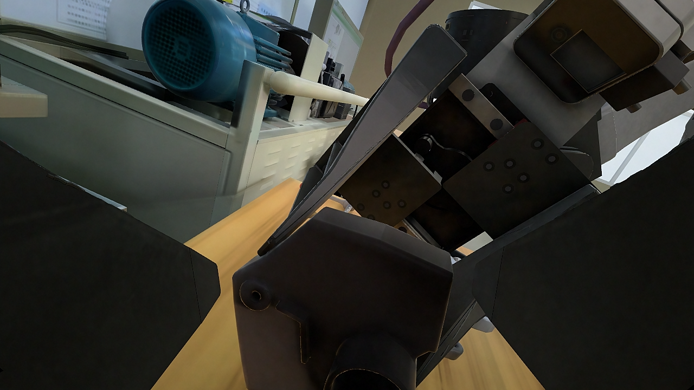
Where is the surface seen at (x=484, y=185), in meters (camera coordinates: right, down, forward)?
(0.071, -0.005, 0.148)

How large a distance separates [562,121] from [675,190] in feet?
0.397

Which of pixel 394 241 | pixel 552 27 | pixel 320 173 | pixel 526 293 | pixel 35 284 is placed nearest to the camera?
pixel 35 284

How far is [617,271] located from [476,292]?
5.2cm

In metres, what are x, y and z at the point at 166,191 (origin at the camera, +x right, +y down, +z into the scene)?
(-0.426, -0.008, 0.684)

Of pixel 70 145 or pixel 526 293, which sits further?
pixel 70 145

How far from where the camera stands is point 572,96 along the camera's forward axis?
0.429 ft

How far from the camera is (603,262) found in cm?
5.1

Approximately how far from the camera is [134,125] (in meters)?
0.653

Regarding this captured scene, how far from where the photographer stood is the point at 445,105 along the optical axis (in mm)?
161

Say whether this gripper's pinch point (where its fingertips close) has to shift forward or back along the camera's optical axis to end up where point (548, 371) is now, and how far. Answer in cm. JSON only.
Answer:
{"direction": "back", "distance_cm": 3.3}

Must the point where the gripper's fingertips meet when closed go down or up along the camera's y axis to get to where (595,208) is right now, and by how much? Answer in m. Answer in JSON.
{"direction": "up", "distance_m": 0.018}

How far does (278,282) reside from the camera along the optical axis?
0.344ft

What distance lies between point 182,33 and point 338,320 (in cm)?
78.9

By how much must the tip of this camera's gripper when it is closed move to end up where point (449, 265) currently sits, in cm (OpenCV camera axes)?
(3.4, 0.2, -0.3)

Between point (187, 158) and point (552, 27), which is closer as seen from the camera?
point (552, 27)

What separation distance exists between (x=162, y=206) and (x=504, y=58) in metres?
0.769

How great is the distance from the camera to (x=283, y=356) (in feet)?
0.371

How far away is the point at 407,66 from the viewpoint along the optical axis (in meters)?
0.129

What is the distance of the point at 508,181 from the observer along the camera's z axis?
0.470 ft

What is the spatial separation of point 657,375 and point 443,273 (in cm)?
4.9

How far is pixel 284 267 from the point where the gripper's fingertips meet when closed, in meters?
0.023

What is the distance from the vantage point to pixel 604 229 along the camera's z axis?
5.1cm

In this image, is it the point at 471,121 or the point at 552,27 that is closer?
the point at 552,27

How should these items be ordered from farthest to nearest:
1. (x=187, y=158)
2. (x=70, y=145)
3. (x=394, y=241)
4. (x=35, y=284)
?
(x=70, y=145) → (x=187, y=158) → (x=394, y=241) → (x=35, y=284)

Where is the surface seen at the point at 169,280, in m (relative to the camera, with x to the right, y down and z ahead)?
(-0.044, 0.021, 0.072)

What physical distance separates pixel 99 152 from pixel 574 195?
904mm
